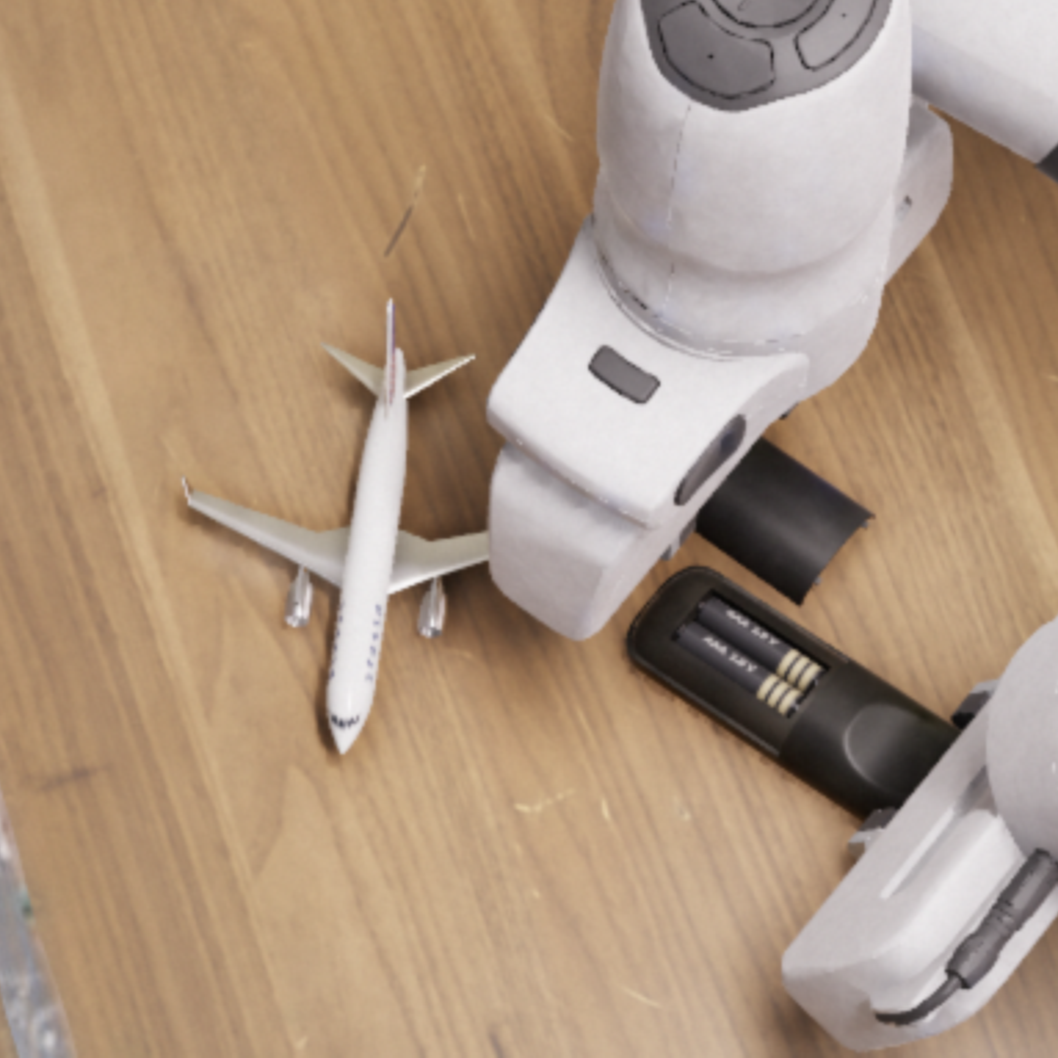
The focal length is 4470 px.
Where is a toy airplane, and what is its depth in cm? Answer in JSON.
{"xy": [393, 556], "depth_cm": 144.5}
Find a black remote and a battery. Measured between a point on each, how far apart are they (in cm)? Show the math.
Black remote: pixel (885, 744), depth ≈ 140.2 cm
Battery: pixel (741, 642), depth ≈ 142.2 cm
Gap across the image ≈ 5.4 cm
Depth gap = 142.2 - 140.2 = 2.0 cm
Total distance = √(gap across the image² + depth gap²) = √(5.4² + 2.0²) = 5.8 cm
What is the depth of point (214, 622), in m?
1.450
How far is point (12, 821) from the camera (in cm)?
141.9
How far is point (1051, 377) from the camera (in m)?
1.485
